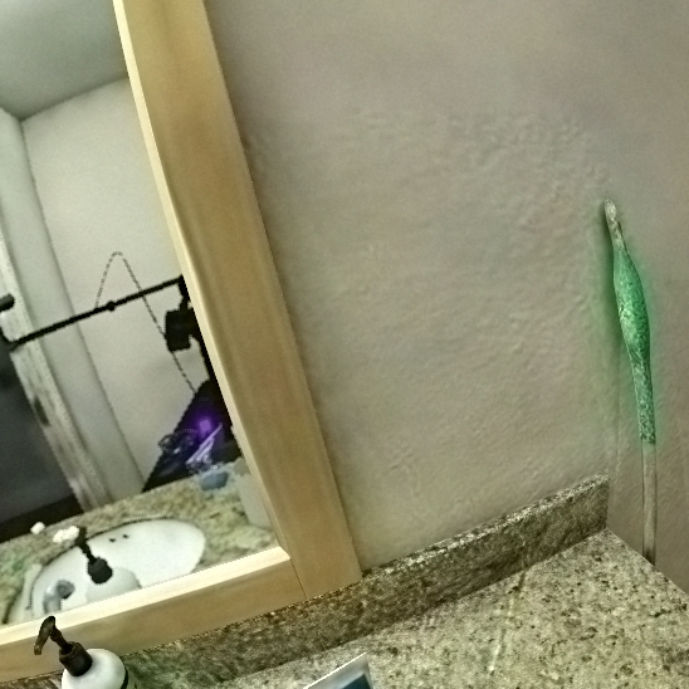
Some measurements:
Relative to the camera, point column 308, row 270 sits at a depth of 14 in.
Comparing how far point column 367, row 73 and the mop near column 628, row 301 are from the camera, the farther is the mop near column 628, row 301.
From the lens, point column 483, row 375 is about 16 in away.
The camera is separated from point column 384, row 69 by 13 in.
